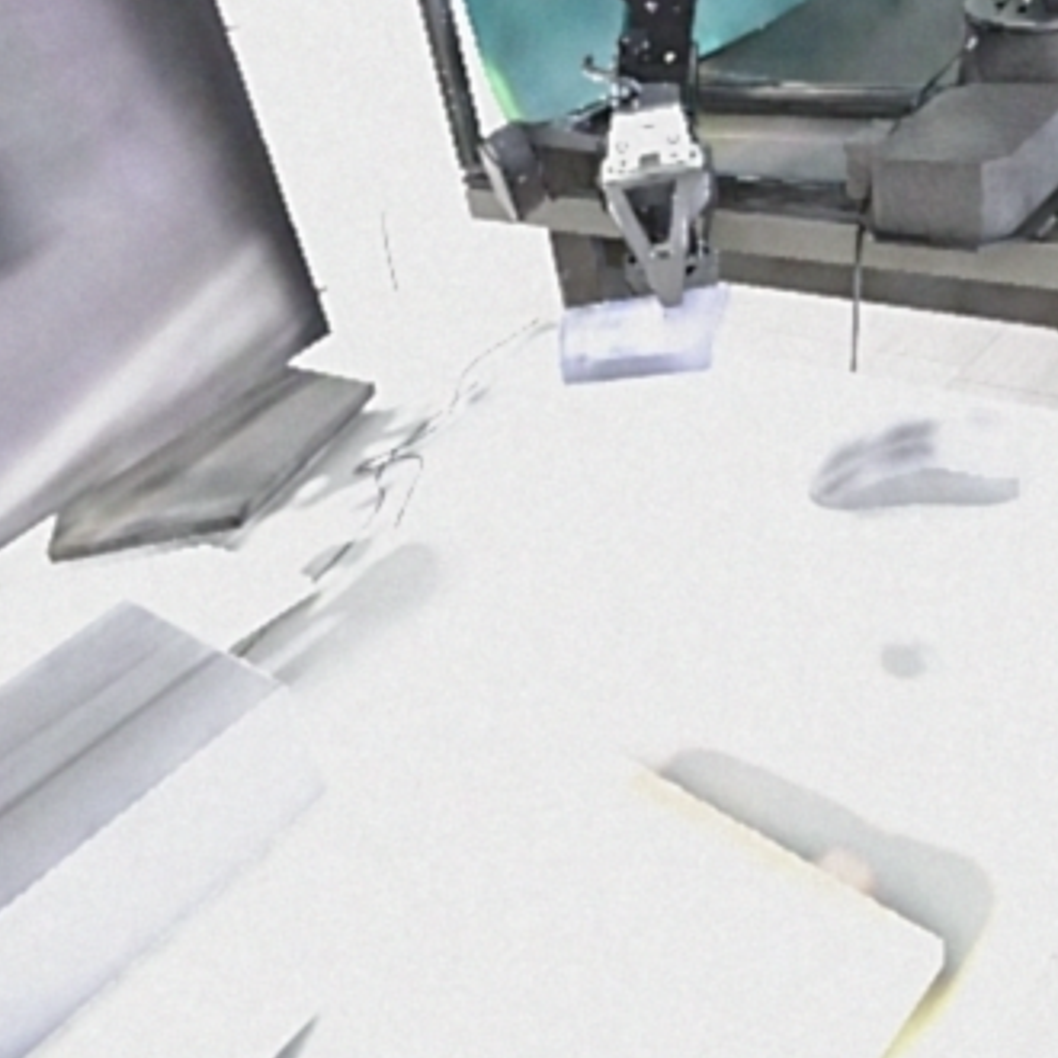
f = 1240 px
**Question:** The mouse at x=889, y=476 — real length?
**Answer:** It measures roughly 0.099 m.

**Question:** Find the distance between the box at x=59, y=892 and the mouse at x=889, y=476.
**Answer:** They're about 0.391 m apart.

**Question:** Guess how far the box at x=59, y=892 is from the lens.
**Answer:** Looks like 0.433 m.

